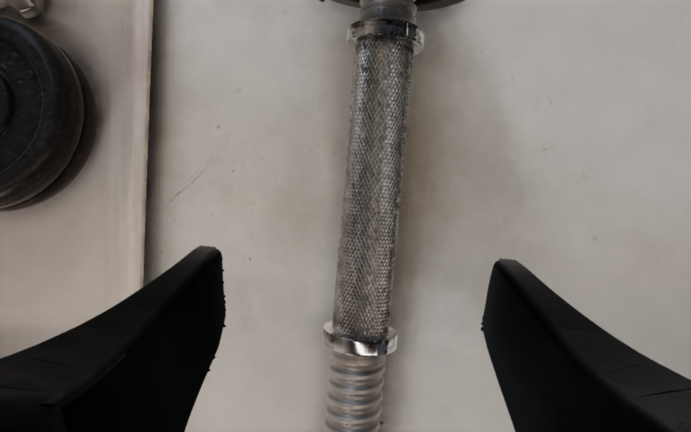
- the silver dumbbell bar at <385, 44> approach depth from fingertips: 0.10 m
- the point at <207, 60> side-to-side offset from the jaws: Left: 0.08 m
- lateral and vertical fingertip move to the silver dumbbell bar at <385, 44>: Right: 0.01 m, up: 0.05 m
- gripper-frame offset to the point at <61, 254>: Left: 0.15 m, down: 0.05 m, forward: 0.10 m
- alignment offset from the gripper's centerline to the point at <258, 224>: Left: 0.05 m, down: 0.04 m
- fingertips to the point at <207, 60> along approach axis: 0.15 m
